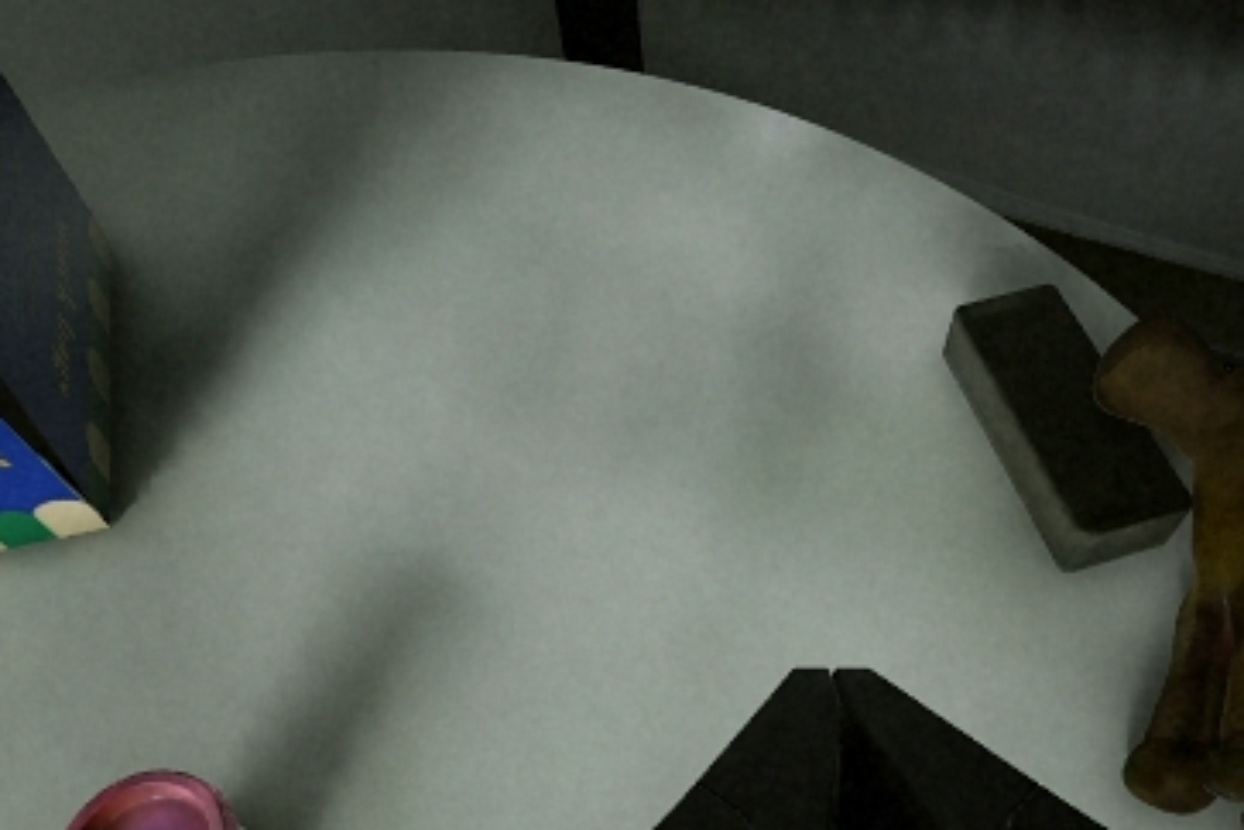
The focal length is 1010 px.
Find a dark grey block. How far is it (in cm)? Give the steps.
Location: (1019, 378)
Edges: (994, 296), (1136, 552)
Span in the image = sqrt((1136 - 994)^2 + (552 - 296)^2) = 293 px
Real span: about 12.8 cm
Depth = focal length * real span / span in the image = 1010 * 12.8 / 293 = 44.1 cm
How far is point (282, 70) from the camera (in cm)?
56.4
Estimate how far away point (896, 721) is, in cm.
9.1
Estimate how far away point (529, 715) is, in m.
0.380
